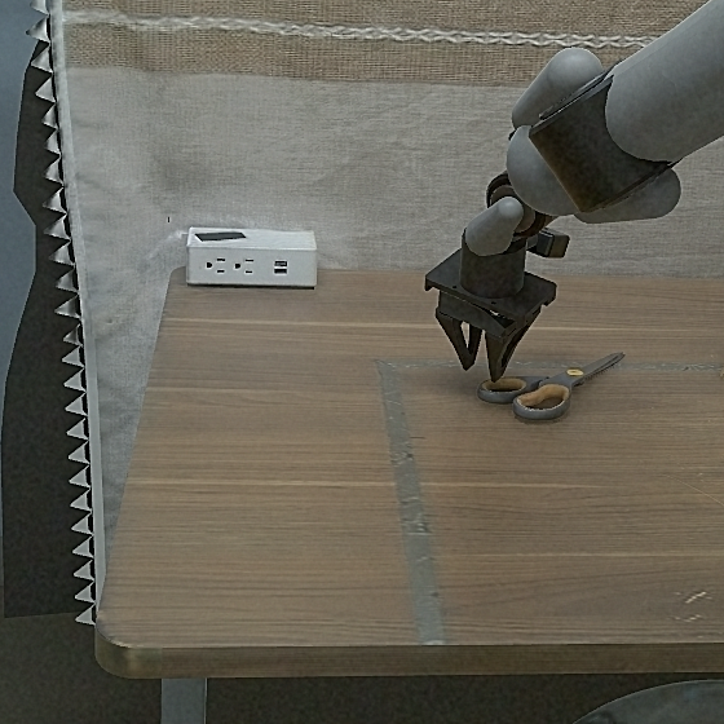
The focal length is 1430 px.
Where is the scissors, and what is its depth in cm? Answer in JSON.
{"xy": [525, 394], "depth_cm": 128.9}
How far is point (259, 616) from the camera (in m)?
0.95
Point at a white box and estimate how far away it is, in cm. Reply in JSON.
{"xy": [286, 260], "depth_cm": 153.4}
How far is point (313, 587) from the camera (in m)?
0.99
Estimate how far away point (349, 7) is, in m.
1.51
